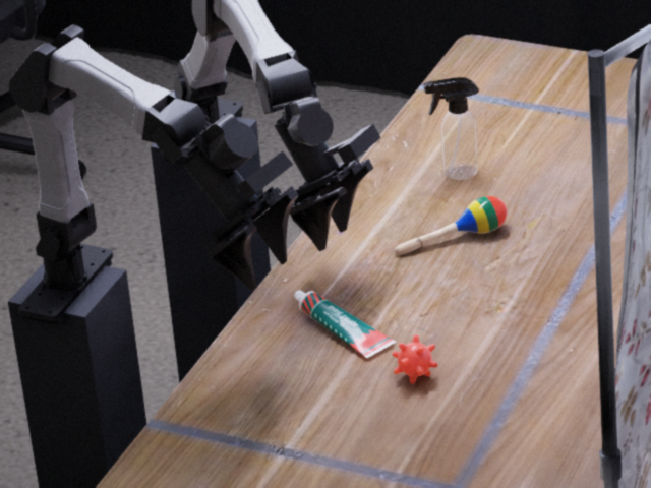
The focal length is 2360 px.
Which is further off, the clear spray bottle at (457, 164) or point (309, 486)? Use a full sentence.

Of the two, the clear spray bottle at (457, 164) and point (309, 486), the farther is the clear spray bottle at (457, 164).

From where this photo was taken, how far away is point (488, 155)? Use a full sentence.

The depth of point (488, 155) is 402 cm.

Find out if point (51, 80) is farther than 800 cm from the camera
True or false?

false

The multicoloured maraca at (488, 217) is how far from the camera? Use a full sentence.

The depth of the multicoloured maraca at (488, 217) is 378 cm.

